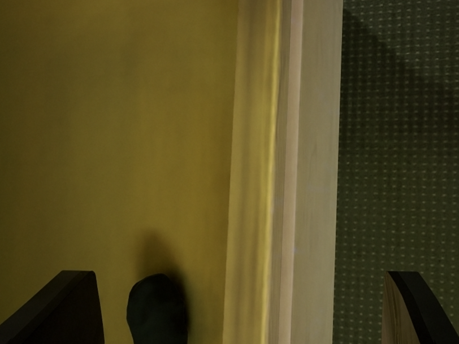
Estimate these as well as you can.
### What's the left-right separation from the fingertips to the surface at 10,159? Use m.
left: 0.28 m

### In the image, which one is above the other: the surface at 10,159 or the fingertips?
the surface at 10,159

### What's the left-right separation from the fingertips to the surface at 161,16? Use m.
left: 0.11 m

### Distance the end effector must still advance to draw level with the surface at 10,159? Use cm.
33 cm

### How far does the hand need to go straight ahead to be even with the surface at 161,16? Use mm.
329 mm

